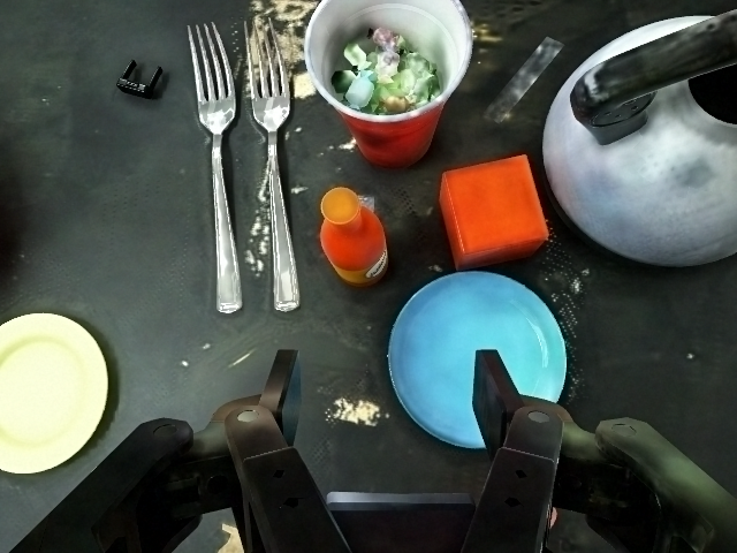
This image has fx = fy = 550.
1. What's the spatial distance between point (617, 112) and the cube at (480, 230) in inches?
About 3.4 inches apart.
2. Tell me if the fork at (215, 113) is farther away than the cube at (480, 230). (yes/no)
yes
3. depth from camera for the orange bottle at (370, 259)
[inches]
10.8 inches or so.
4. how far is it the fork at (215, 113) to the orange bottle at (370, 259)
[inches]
6.7 inches
